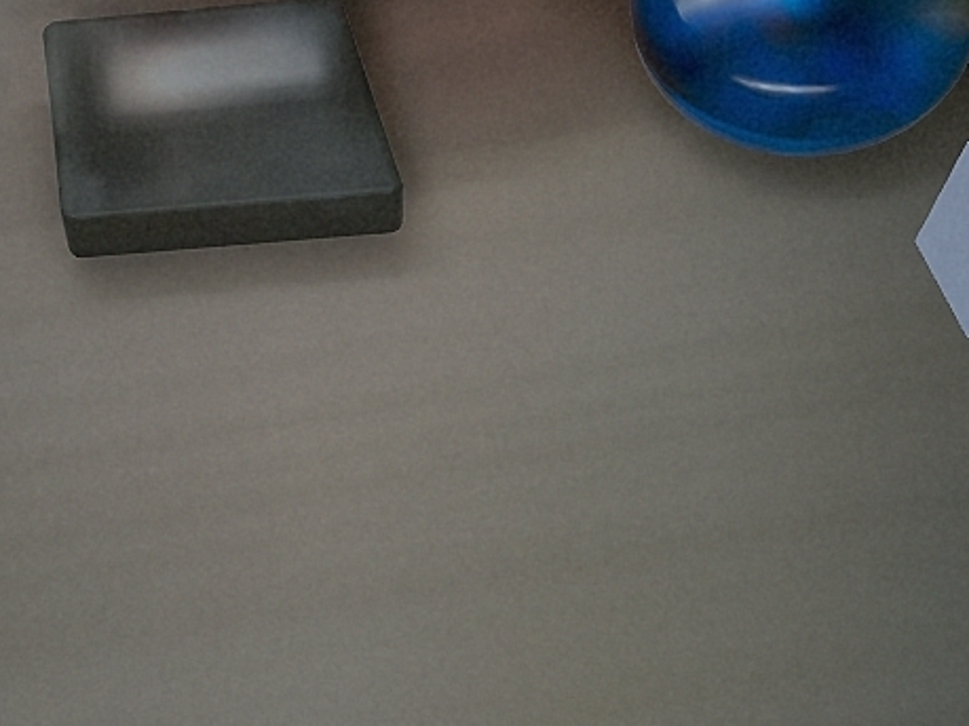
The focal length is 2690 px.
[INFO] width (the dark grey rectangular block at pixel (277, 121)): 68 mm
[INFO] the dark grey rectangular block at pixel (277, 121) depth value: 559 mm
